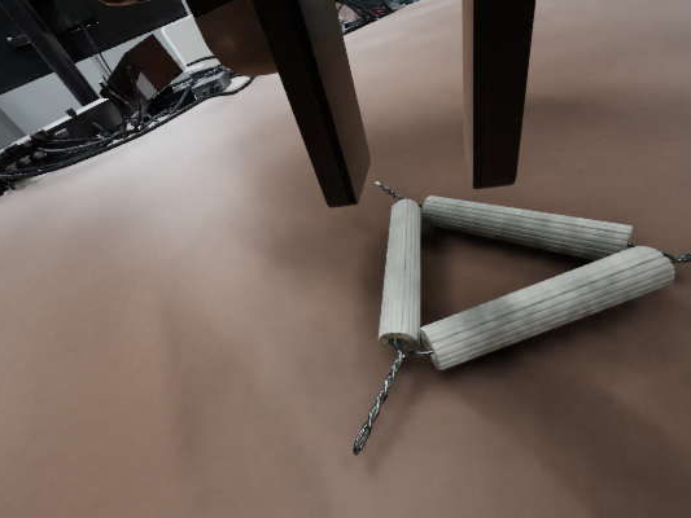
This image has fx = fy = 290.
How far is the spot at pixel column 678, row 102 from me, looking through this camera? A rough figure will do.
13 cm
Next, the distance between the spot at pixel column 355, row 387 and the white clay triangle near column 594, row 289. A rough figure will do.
6 cm
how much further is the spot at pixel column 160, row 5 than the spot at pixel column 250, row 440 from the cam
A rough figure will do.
56 cm
